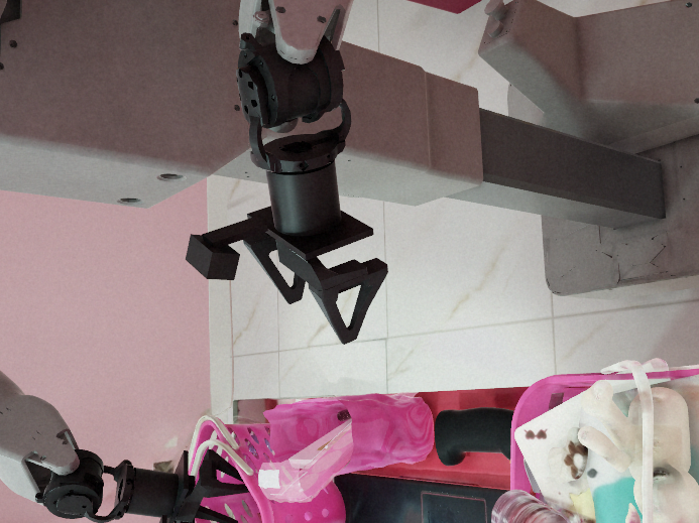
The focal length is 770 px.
> Work out how far the pink plastic bag @ (392, 439) is from the camera's viewpoint.
85.5 centimetres
> Depth-wise, the pink plastic packaging @ (306, 485) or the spot at (668, 224): which comes first?
The pink plastic packaging @ (306, 485)
> What's the range from the camera to the spot at (191, 91)?
88.2 centimetres
> Say which is nearer to the lens: the spot at (622, 422) or the spot at (321, 185).
The spot at (622, 422)
> depth from camera for the spot at (288, 150)
63.9 centimetres
> Does the spot at (629, 372) appear closer to the camera than the spot at (211, 9) in this picture? True or false?
True
